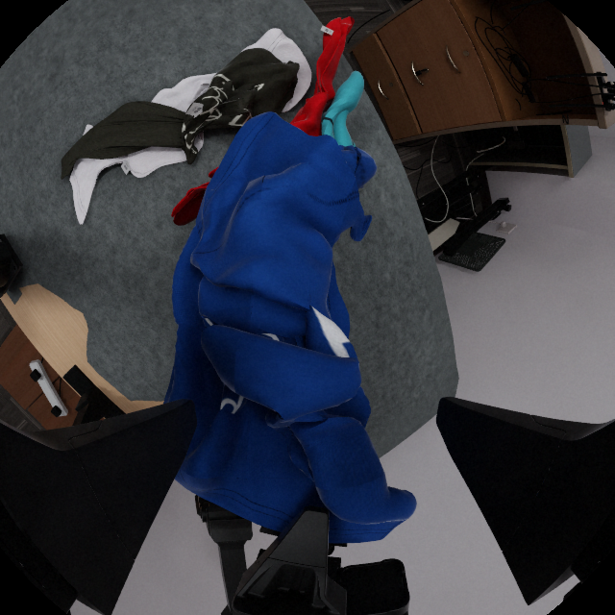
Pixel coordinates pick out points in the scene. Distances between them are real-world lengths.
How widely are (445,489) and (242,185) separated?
2.378ft

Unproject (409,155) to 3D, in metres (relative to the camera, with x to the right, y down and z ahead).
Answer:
(0.529, -0.787, 1.164)

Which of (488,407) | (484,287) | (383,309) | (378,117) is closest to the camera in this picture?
(488,407)

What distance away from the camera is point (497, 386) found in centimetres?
63.0

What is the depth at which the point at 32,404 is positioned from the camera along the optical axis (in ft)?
2.066

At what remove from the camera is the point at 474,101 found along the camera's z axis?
0.587m

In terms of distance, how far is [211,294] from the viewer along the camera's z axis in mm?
132

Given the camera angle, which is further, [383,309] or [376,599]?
[383,309]

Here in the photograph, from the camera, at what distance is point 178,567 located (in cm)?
50.5

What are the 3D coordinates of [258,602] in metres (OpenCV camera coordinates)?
(-0.025, 0.150, 0.075)

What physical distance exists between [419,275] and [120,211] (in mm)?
469

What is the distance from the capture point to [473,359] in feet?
2.455

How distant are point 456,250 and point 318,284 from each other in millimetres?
1328

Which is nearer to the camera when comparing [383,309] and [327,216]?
[327,216]

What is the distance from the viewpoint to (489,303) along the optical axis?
88.9cm

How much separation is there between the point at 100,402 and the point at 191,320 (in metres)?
0.317

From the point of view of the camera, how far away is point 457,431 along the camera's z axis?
0.068 m
